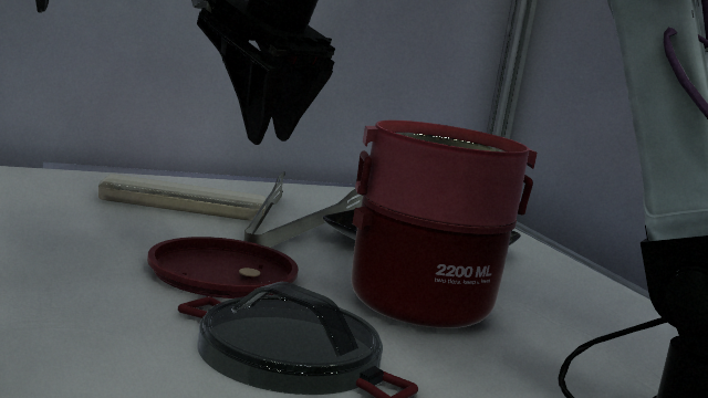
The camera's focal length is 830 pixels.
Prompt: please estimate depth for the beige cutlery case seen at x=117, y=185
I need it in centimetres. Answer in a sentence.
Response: It's roughly 101 centimeters from the lens.

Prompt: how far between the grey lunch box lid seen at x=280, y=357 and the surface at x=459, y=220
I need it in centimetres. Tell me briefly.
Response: Somewhere around 21 centimeters.

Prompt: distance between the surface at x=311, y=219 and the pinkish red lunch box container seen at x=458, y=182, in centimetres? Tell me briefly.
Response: approx 32 centimeters

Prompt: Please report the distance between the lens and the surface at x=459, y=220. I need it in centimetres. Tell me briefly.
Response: 72 centimeters from the camera.

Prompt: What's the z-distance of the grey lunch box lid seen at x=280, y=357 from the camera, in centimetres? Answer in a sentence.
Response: The grey lunch box lid seen at x=280, y=357 sits about 60 centimeters away.

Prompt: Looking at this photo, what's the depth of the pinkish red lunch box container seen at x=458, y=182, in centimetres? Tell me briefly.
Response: Looks like 72 centimeters.

